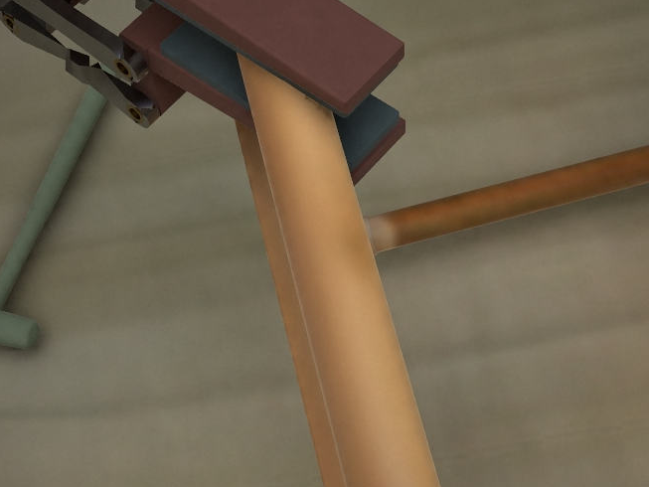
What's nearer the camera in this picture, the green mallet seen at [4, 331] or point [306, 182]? Point [306, 182]
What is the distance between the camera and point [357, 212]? 31.3 cm
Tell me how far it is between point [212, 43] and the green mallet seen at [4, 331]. 39.3 cm
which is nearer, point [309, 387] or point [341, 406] Point [341, 406]
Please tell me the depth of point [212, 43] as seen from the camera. 35.8 cm
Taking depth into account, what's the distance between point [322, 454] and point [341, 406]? 6.1 cm
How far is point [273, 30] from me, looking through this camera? 32.4 cm
